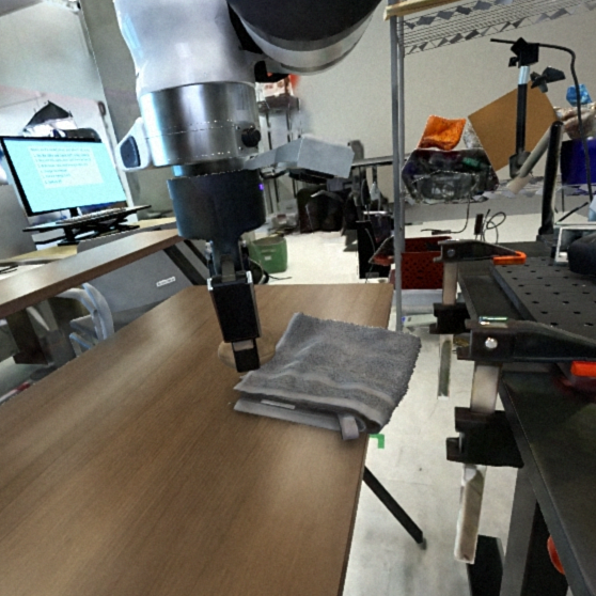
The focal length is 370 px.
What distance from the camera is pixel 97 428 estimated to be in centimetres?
38.7

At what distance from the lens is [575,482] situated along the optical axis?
0.642 feet

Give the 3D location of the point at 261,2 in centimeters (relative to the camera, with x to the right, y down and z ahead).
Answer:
(-1.7, -13.4, 17.1)

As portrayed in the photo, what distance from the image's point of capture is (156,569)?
240 mm

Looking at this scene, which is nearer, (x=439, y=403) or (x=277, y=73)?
(x=277, y=73)

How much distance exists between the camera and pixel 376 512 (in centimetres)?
104.3

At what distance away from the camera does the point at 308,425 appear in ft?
1.172

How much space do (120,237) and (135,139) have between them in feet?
2.930

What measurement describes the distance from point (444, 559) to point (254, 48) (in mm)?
1105

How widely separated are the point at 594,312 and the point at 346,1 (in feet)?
1.080

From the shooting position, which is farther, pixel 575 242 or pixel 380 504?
pixel 380 504

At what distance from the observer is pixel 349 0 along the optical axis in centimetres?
17.1

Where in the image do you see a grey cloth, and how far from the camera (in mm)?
(315, 374), 388 mm

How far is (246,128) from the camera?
26.5cm

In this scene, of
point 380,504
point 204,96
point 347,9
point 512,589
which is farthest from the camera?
point 380,504

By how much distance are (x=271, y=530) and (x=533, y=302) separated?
1.046ft

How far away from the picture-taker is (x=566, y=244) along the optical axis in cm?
47.8

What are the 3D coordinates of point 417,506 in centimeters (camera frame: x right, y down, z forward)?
(33.2, 58.8, 104.7)
